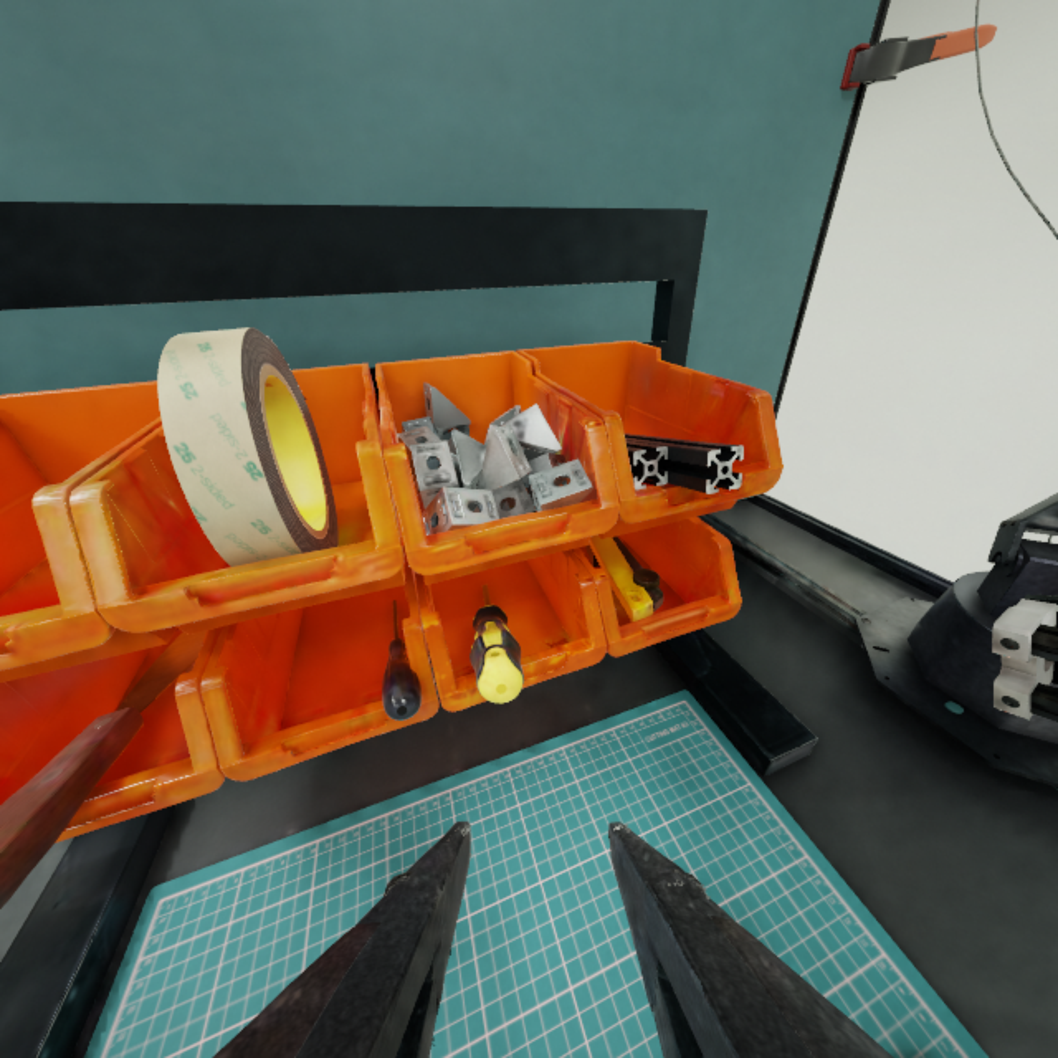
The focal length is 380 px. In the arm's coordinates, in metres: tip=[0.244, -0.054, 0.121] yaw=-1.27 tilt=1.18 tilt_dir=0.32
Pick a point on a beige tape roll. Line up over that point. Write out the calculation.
Beige tape roll: pixel (212, 424)
Where the gripper would land: (552, 1020)
Error right in the picture ≈ -0.110 m
Error up in the picture ≈ 0.088 m
Picture right, in the arm's axes = (cos(yaw), sin(yaw)) = (cos(-1.27), sin(-1.27)) = (0.296, -0.955)
Picture up, in the arm's axes = (-sin(yaw), cos(yaw)) = (0.955, 0.296)
Move = error right · picture right + error up · picture up = -0.110 · (0.296, -0.955) + 0.088 · (0.955, 0.296) = (0.051, 0.131) m
Target = tip + move = (0.244, -0.054) + (0.051, 0.131) = (0.295, 0.077) m
Length of the move = √(0.051² + 0.131²) = 0.141 m
Already lined up (within 0.02 m)? 0.141 ≥ 0.02, so no
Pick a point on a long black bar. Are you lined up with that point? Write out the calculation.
Long black bar: pixel (128, 271)
Where the gripper would land: (552, 1020)
Error right in the picture ≈ -0.218 m
Error up in the picture ≈ 0.209 m
Picture right, in the arm's axes = (cos(yaw), sin(yaw)) = (cos(-1.27), sin(-1.27)) = (0.296, -0.955)
Picture up, in the arm's axes = (-sin(yaw), cos(yaw)) = (0.955, 0.296)
Move = error right · picture right + error up · picture up = -0.218 · (0.296, -0.955) + 0.209 · (0.955, 0.296) = (0.135, 0.270) m
Target = tip + move = (0.244, -0.054) + (0.135, 0.270) = (0.379, 0.216) m
Length of the move = √(0.135² + 0.270²) = 0.302 m
Lined up (within 0.02 m)? 0.302 ≥ 0.02, so no
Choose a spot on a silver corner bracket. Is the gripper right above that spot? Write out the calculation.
Silver corner bracket: pixel (501, 445)
Where the gripper would land: (552, 1020)
Error right in the picture ≈ -0.013 m
Error up in the picture ≈ 0.139 m
Picture right, in the arm's axes = (cos(yaw), sin(yaw)) = (cos(-1.27), sin(-1.27)) = (0.296, -0.955)
Picture up, in the arm's axes = (-sin(yaw), cos(yaw)) = (0.955, 0.296)
Move = error right · picture right + error up · picture up = -0.013 · (0.296, -0.955) + 0.139 · (0.955, 0.296) = (0.129, 0.054) m
Target = tip + move = (0.244, -0.054) + (0.129, 0.054) = (0.373, 0.000) m
Length of the move = √(0.129² + 0.054²) = 0.140 m
Lined up (within 0.02 m)? 0.140 ≥ 0.02, so no
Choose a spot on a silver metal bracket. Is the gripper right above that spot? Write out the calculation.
Silver metal bracket: pixel (440, 506)
Where the gripper would land: (552, 1020)
Error right in the picture ≈ -0.043 m
Error up in the picture ≈ 0.115 m
Picture right, in the arm's axes = (cos(yaw), sin(yaw)) = (cos(-1.27), sin(-1.27)) = (0.296, -0.955)
Picture up, in the arm's axes = (-sin(yaw), cos(yaw)) = (0.955, 0.296)
Move = error right · picture right + error up · picture up = -0.043 · (0.296, -0.955) + 0.115 · (0.955, 0.296) = (0.097, 0.075) m
Target = tip + move = (0.244, -0.054) + (0.097, 0.075) = (0.341, 0.021) m
Length of the move = √(0.097² + 0.075²) = 0.123 m
Lined up (within 0.02 m)? 0.123 ≥ 0.02, so no
